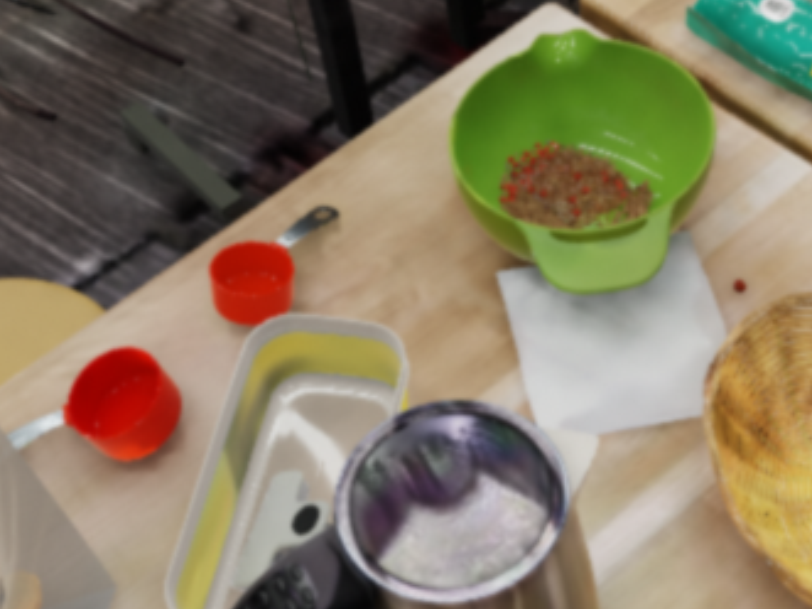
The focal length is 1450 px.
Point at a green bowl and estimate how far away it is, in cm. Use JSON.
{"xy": [636, 87], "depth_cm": 108.3}
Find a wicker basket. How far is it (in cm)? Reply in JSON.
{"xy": [798, 472], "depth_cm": 94.0}
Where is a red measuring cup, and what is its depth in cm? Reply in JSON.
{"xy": [239, 286], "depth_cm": 108.5}
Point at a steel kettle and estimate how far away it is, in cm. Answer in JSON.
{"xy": [494, 556], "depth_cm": 69.4}
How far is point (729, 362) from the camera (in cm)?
93.2
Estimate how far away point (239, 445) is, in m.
0.98
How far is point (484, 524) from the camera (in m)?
0.70
